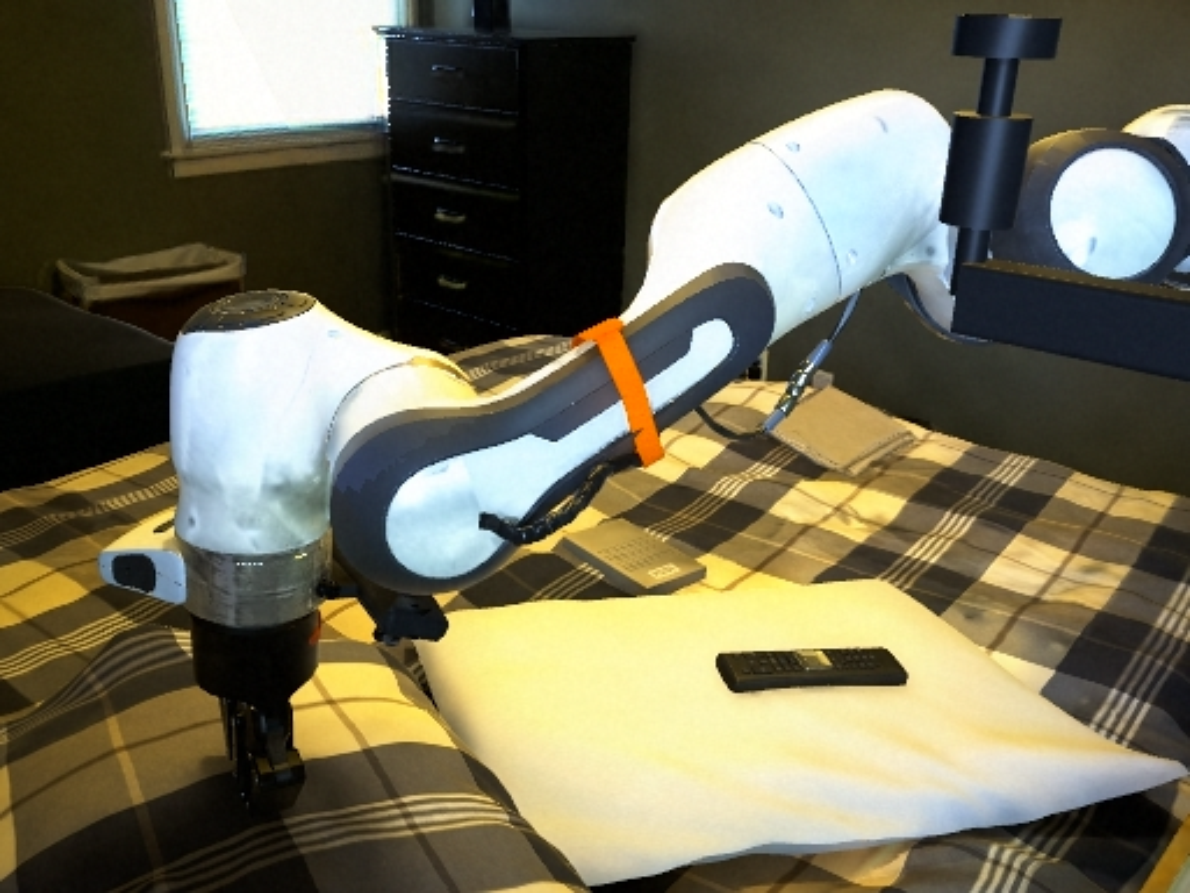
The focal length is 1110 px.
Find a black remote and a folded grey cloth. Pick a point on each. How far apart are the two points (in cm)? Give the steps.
Black remote: pixel (744, 673), depth: about 108.9 cm
Folded grey cloth: pixel (847, 424), depth: about 183.7 cm
Offset in the image plane: about 37.5 cm
Depth offset = 183.7 - 108.9 = 74.8 cm
Distance = sqrt(offset in the image plane^2 + depth offset^2) = sqrt(37.5^2 + 74.8^2) = 83.7 cm
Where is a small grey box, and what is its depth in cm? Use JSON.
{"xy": [637, 561], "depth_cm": 143.8}
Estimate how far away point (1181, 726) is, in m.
1.188
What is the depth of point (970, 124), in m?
0.354
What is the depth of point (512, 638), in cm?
115.9
